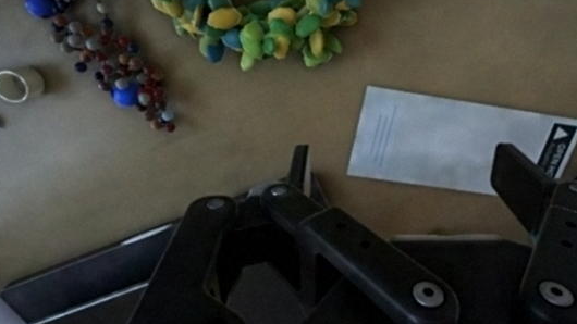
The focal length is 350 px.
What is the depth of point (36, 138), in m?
0.321
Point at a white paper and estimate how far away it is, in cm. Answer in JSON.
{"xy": [456, 145], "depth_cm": 33.8}
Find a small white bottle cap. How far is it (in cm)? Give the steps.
Position in the image: (13, 82)
Edge pixels: (14, 68), (22, 100)
Apparent size = sqrt((22 - 14)**2 + (100 - 68)**2) = 33 px
True size ~ 2.8 cm
Distance from the camera = focal length * true size / apparent size = 350 * 2.8 / 33 = 29.7 cm
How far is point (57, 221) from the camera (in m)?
0.352
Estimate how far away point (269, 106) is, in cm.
32.0
